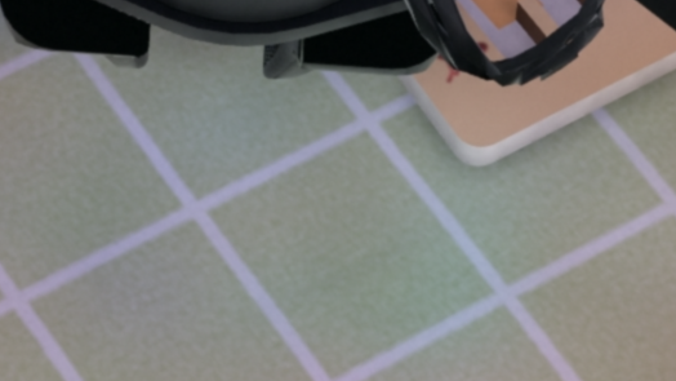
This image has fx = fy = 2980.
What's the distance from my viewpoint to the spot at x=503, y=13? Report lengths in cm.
58.6 cm
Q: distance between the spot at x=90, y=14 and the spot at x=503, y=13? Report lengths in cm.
13.9 cm
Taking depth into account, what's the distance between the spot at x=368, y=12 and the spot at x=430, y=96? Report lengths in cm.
11.9 cm
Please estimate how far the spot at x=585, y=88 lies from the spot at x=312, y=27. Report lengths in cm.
13.2 cm
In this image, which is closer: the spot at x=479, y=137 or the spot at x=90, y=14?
The spot at x=90, y=14
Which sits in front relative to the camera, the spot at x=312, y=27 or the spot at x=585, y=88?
The spot at x=312, y=27
